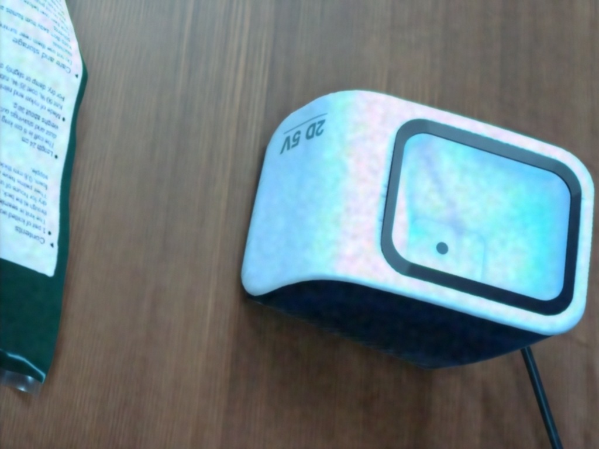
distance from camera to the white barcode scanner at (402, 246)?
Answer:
61.2 cm
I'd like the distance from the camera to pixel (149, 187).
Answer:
59.8 cm
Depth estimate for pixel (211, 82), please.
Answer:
63.5 cm
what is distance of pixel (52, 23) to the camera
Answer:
56.3 cm
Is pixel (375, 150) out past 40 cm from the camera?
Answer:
Yep
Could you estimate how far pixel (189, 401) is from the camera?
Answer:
57.6 cm
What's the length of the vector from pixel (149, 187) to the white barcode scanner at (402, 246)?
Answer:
10.7 cm
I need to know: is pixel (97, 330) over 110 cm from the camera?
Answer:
Nope
